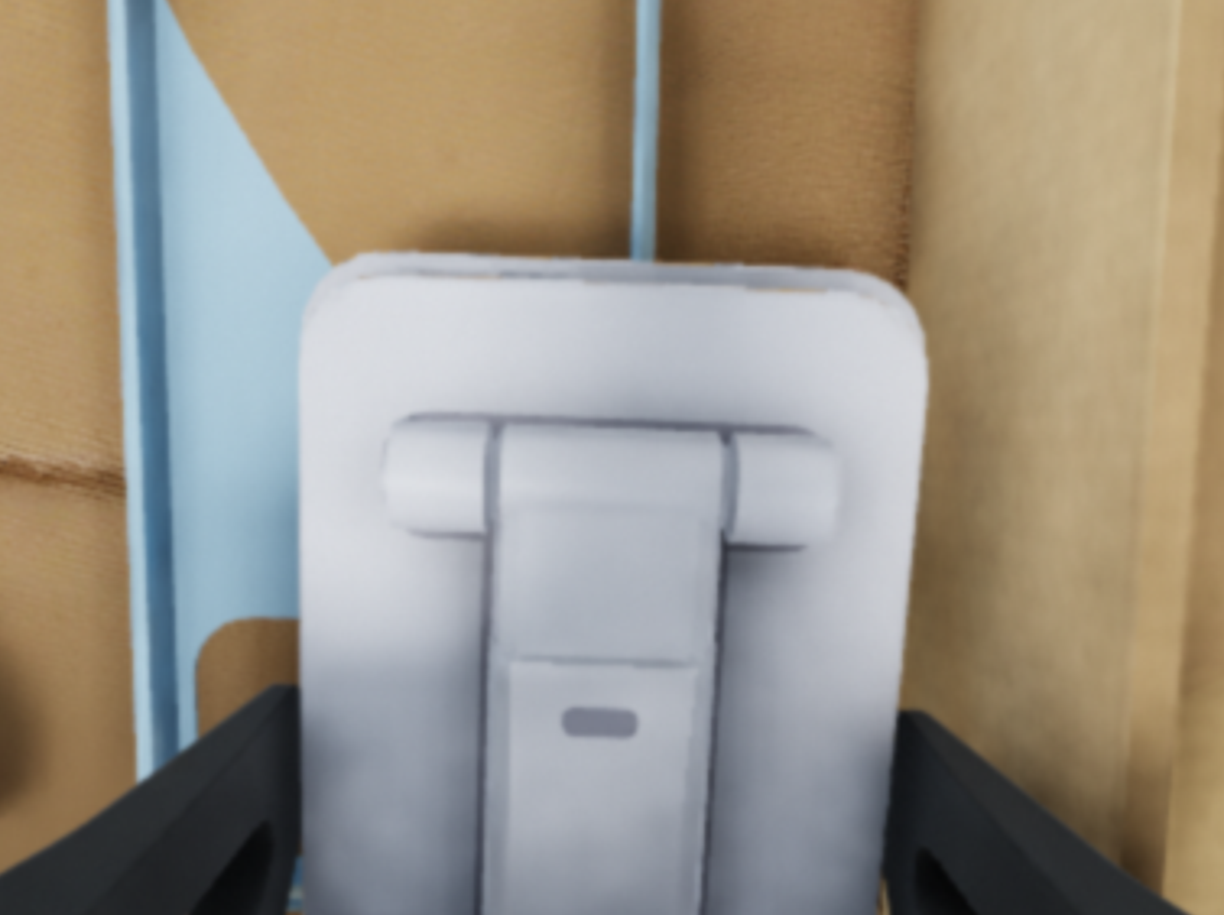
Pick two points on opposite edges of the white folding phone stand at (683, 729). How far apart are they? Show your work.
Real size ≈ 6.3 cm
Edges: (302, 718), (896, 736)
Size in pixels = √((896 - 302)² + (736 - 718)²) = 594 px
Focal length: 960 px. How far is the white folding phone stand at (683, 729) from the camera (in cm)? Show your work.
Depth = focal length × real size / size in pixels = 960 × 6.3 / 594 = 10.2 cm
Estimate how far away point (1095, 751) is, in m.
0.09
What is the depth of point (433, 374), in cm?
9.6
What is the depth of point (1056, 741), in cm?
9.5
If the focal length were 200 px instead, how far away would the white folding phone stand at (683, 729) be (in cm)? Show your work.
Depth = focal length × real size / size in pixels = 200 × 6.3 / 594 = 2.1 cm
